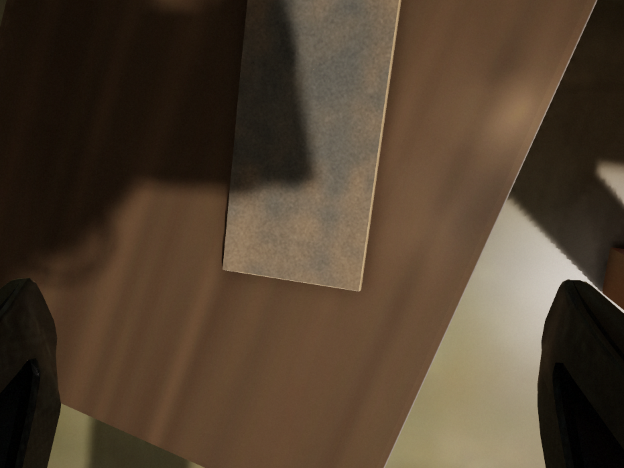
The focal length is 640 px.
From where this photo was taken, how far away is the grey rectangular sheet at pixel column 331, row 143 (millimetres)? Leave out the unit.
272
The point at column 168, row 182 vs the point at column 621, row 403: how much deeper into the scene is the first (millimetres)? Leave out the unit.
215
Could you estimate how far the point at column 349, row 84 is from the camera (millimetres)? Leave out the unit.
266
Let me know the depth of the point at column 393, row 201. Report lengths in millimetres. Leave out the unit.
276
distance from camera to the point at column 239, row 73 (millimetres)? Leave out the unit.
277
